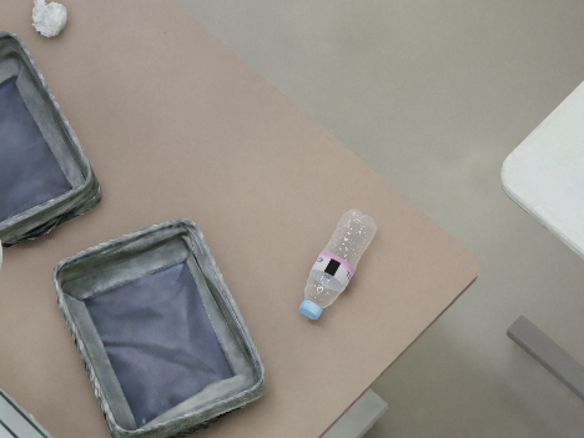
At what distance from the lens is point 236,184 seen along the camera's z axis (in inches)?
118.38

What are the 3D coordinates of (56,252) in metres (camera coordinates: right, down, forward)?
(-0.340, 0.049, 2.967)

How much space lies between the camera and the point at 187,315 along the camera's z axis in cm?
292.2

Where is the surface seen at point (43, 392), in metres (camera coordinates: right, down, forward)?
(-0.349, 0.244, 2.883)

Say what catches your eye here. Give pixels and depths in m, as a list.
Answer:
- clear plastic bottle (361, 228): 2.920 m
- grey fabric basket (147, 387): 2.878 m
- crumpled white paper ball (48, 26): 3.085 m

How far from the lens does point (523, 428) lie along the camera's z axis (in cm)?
378.2

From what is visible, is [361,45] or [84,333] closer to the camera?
[84,333]

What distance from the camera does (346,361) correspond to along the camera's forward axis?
2.90m

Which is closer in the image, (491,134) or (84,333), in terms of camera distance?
(84,333)

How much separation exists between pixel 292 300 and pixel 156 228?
21.9cm

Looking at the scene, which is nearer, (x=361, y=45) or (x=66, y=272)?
(x=66, y=272)

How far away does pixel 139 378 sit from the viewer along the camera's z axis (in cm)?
288.5

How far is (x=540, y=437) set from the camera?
12.384 ft

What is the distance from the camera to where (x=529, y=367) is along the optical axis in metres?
3.83

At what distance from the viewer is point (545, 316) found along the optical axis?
12.691 feet

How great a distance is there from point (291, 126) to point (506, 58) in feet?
3.74

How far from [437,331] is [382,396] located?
0.17 m

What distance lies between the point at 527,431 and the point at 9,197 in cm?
122.8
